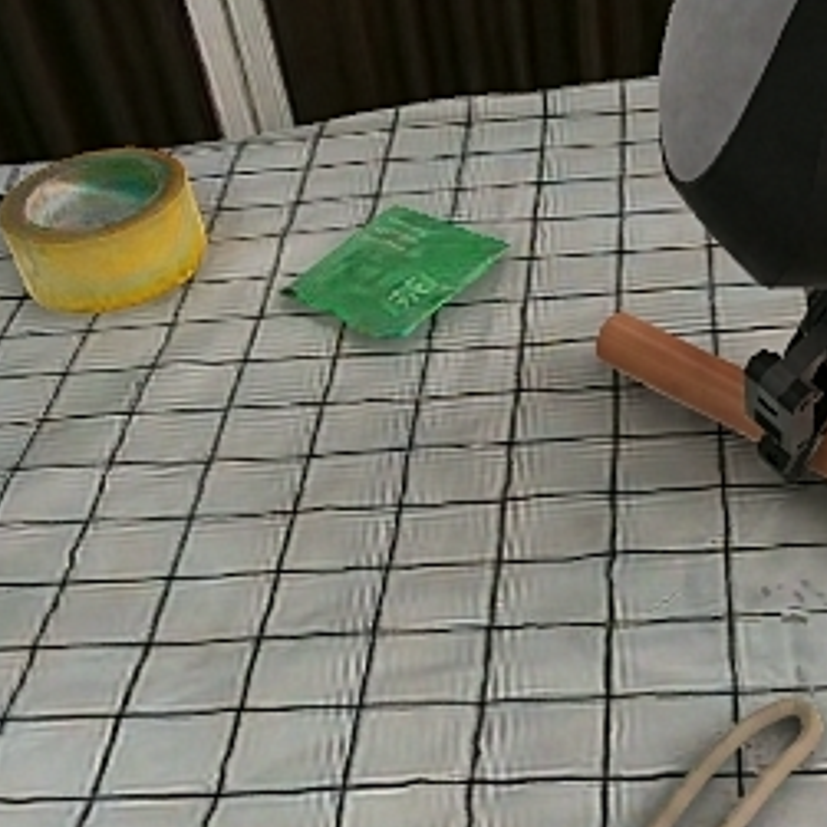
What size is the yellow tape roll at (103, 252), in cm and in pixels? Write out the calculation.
Real span ≈ 9.7 cm
Edge pixels: (17, 260), (193, 201)
Span in pixels = √((193 − 17)² + (260 − 201)²) = 186 px
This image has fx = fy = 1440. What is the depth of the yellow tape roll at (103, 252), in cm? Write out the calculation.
Distance = focal length × real span / span in pixels = 1440 × 9.7 / 186 = 75.1 cm
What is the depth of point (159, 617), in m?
0.600
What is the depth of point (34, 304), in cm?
79.2
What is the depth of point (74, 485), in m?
0.669
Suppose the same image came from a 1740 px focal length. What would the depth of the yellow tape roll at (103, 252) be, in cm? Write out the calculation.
Distance = focal length × real span / span in pixels = 1740 × 9.7 / 186 = 90.7 cm
